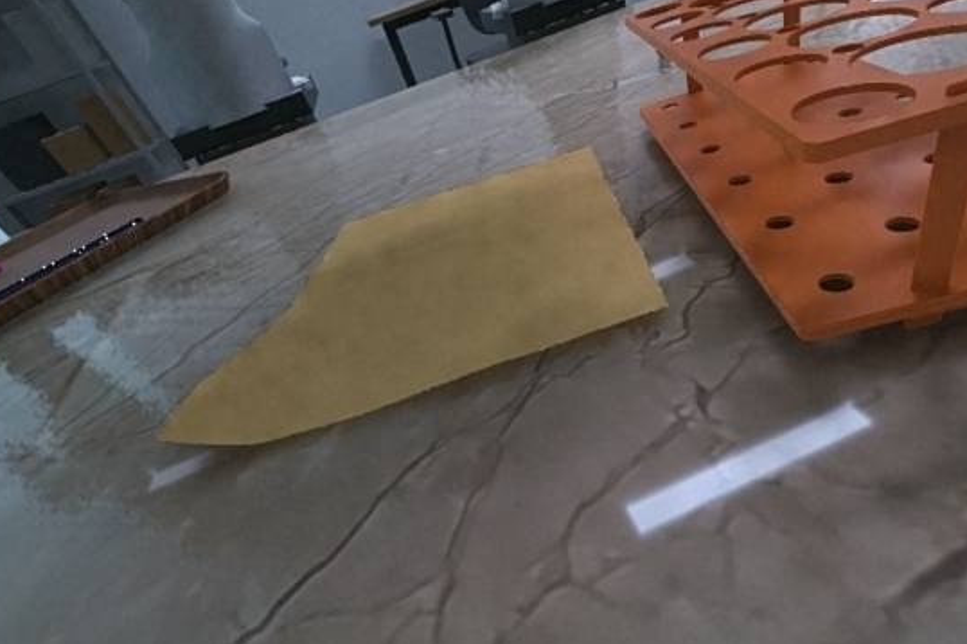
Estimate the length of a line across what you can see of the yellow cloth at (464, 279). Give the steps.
Real size ≈ 15.5 cm
Endpoints: (217, 367), (627, 222)
Size in the image = √((627 − 217)² + (367 − 222)²) = 435 px
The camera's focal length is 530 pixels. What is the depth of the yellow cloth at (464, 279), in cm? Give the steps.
Distance = focal length × real size ÷ size in the image = 530 × 15.5 ÷ 435 = 18.9 cm
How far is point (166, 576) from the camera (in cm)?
13.0
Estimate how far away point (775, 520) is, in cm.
9.9
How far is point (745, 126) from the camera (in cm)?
21.8
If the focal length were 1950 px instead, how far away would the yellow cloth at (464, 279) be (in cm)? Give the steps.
Distance = focal length × real size ÷ size in the image = 1950 × 15.5 ÷ 435 = 69.5 cm
